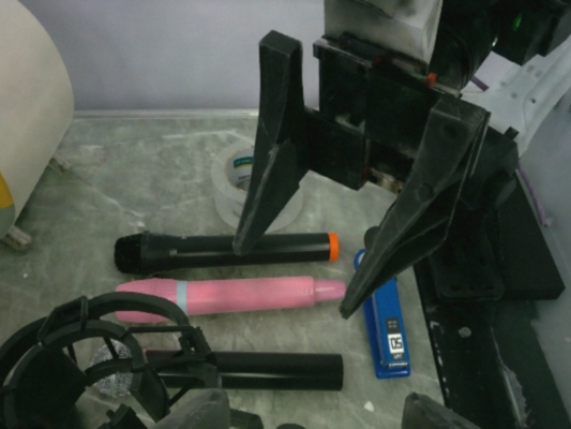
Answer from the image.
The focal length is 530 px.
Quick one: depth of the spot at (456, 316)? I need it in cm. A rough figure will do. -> 56 cm
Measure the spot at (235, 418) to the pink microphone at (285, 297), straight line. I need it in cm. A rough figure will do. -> 35 cm
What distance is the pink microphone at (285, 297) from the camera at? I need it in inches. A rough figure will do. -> 22 in
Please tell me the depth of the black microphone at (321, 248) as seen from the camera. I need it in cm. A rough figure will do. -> 58 cm
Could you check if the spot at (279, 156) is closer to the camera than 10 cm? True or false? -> false
